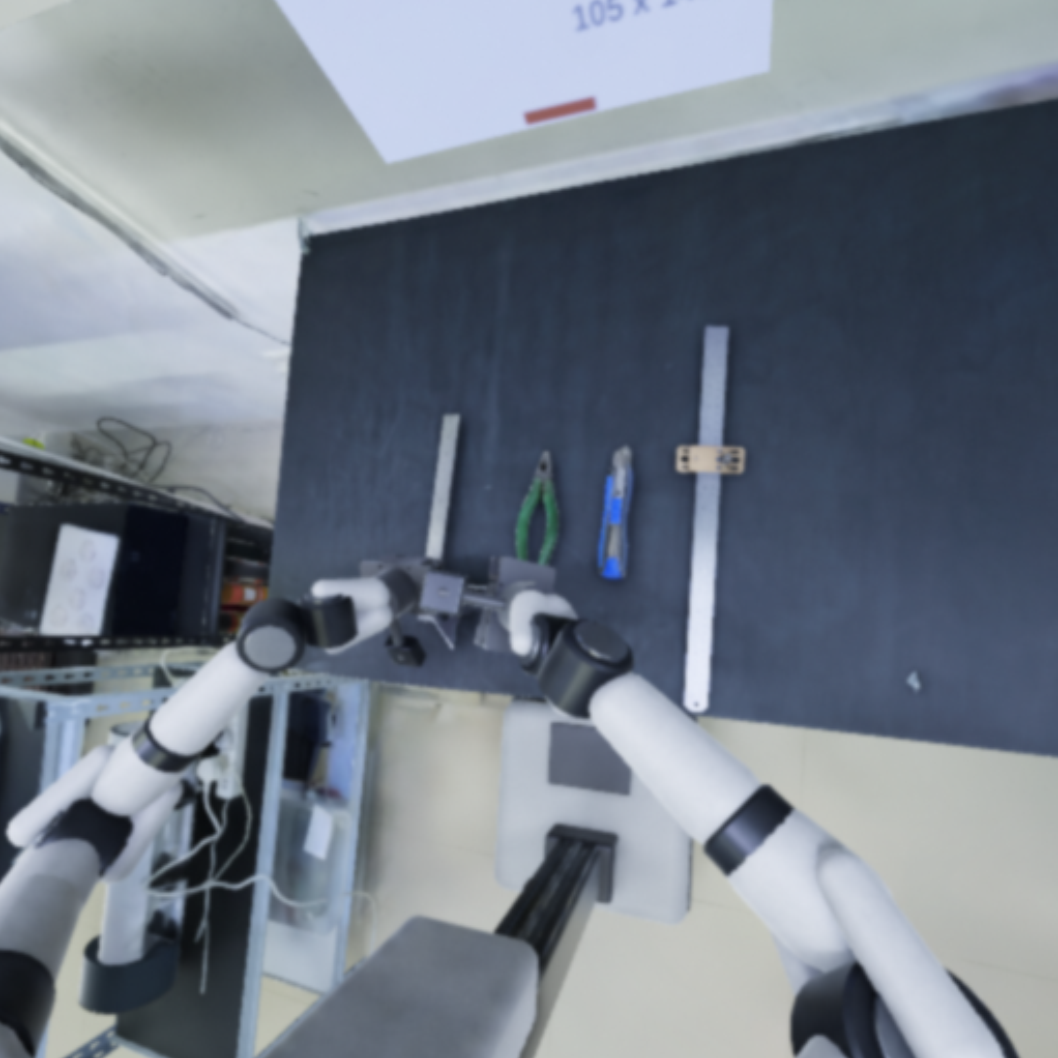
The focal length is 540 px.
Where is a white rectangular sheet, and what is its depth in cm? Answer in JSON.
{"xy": [77, 574], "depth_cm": 139.5}
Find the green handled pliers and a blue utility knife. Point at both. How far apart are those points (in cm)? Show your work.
Green handled pliers: pixel (547, 549), depth: about 71.3 cm
Blue utility knife: pixel (611, 553), depth: about 69.3 cm
Gap across the image: about 8.2 cm
Depth gap = 71.3 - 69.3 = 2.0 cm
Straight-line distance = sqrt(gap across the image^2 + depth gap^2) = sqrt(8.2^2 + 2.0^2) = 8.4 cm
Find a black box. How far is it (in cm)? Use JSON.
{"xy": [145, 603], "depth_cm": 143.4}
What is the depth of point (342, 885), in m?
1.471
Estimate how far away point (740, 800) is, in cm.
34.5
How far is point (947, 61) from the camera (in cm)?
59.1
